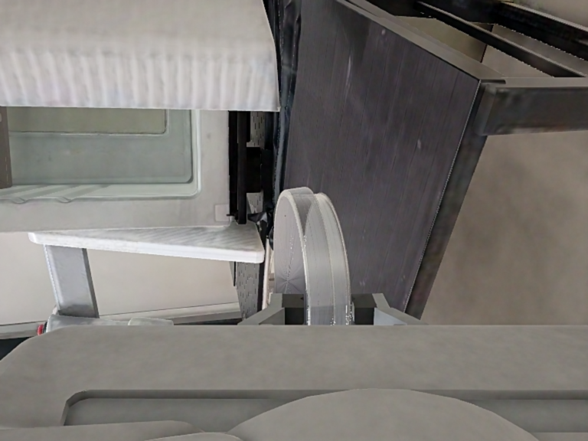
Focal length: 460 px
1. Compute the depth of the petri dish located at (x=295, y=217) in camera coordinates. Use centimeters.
about 20.9 centimeters
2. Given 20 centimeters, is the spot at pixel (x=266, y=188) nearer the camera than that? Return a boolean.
false
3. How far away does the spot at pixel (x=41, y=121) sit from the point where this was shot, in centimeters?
about 70.5 centimeters
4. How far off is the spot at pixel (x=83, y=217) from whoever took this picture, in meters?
about 0.489 meters
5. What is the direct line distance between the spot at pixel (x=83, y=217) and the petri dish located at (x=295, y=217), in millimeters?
about 359 millimeters
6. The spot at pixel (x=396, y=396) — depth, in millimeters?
about 76 millimeters
